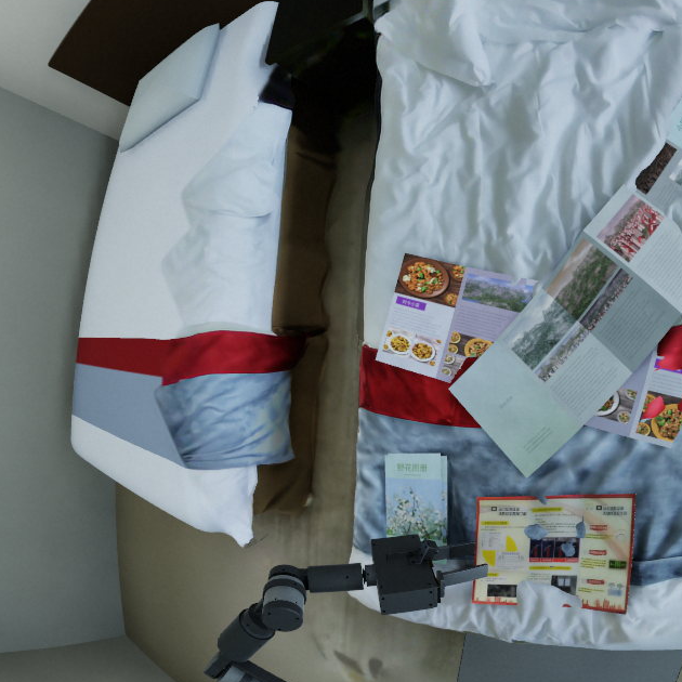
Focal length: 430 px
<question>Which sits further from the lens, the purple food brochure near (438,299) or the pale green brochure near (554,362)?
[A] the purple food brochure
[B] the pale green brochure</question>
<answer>[A]</answer>
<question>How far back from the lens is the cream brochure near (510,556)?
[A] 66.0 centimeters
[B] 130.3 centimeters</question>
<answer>[A]</answer>
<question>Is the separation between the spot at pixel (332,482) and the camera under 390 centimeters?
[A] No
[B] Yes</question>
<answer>[B]</answer>
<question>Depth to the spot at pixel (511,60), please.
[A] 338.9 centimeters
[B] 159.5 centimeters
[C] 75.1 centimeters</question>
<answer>[C]</answer>
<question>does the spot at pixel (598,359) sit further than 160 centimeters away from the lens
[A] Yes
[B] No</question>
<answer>[B]</answer>
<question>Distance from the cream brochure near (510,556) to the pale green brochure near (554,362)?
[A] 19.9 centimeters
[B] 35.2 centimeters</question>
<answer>[B]</answer>
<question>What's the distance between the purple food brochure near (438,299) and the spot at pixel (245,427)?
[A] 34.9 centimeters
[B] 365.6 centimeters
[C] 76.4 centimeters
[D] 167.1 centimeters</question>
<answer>[C]</answer>
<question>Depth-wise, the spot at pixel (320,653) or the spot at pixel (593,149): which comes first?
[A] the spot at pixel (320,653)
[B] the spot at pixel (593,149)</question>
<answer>[B]</answer>
